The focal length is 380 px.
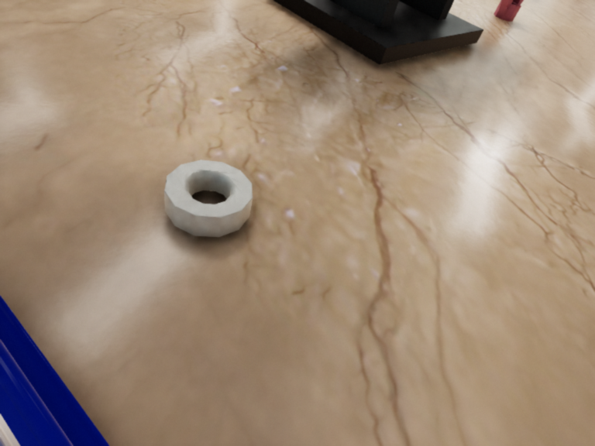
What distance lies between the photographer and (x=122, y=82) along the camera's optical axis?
7.35 inches

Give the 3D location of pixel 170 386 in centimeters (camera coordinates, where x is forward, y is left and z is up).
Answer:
(9.6, 3.2, -4.1)

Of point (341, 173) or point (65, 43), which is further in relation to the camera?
point (65, 43)

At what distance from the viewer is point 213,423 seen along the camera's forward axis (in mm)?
92

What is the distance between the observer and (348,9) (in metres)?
0.304

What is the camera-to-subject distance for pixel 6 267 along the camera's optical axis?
0.108 meters

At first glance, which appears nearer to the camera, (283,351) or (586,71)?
(283,351)

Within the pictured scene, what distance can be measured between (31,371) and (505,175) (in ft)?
0.719

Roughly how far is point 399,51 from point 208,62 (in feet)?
0.469

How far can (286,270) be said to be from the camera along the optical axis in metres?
0.129

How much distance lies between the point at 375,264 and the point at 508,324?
0.167 feet

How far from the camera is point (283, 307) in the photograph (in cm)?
11.9

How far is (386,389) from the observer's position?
0.353ft

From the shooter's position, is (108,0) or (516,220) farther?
(108,0)

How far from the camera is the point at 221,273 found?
12.2cm

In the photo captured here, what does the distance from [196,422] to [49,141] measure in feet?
0.397

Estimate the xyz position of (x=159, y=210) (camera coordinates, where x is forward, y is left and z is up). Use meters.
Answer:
(0.135, 0.049, 0.005)
